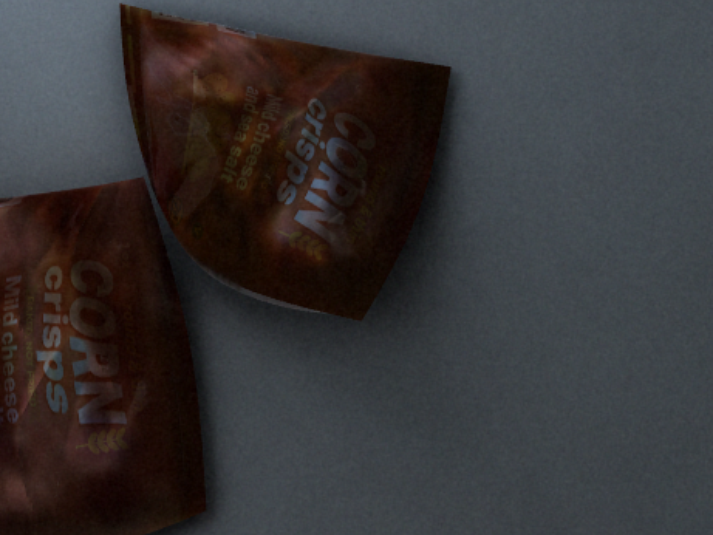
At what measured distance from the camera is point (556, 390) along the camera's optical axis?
1.141m

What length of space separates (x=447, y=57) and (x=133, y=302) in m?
0.190

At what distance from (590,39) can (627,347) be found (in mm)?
147

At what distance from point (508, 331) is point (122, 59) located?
0.216 m

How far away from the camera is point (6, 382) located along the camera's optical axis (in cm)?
109.0

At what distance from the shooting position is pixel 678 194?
117.0cm

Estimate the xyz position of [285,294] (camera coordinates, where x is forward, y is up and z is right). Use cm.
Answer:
(110.9, -1.2, -3.0)

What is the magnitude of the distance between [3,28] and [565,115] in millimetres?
261

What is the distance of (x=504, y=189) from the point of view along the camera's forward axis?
3.832 ft

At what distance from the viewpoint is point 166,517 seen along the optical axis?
3.638 ft

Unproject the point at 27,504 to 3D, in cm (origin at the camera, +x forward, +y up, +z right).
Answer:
(108.8, -10.0, -13.9)

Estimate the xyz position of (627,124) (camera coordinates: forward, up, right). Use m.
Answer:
(1.179, 0.065, 0.123)

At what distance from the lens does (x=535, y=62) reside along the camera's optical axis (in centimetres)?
118.7

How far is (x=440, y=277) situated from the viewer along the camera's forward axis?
3.788ft

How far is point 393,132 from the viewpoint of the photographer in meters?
1.157

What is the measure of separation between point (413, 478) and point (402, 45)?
202mm

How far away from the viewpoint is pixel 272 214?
3.665ft

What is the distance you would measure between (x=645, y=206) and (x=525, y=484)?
0.140 m
